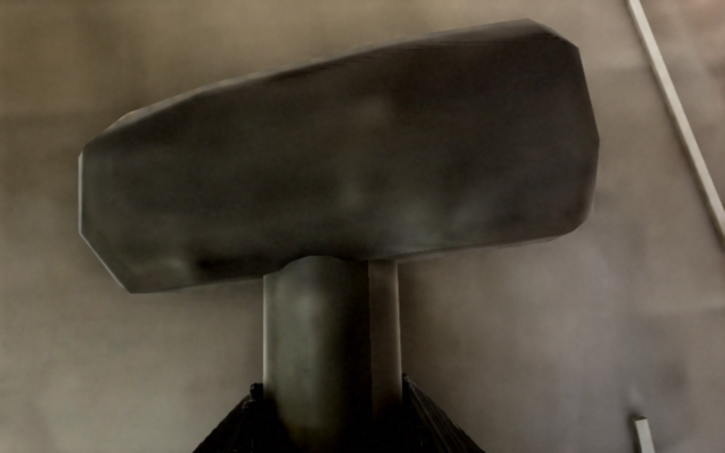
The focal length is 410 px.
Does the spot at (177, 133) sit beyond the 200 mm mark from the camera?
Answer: No
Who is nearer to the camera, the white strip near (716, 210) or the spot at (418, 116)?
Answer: spot at (418, 116)
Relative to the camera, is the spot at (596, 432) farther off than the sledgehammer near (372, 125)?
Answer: Yes
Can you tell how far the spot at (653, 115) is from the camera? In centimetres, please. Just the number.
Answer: 12.5
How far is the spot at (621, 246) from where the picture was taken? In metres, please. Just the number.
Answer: 0.120
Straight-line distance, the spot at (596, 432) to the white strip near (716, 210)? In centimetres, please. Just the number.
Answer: 7.3
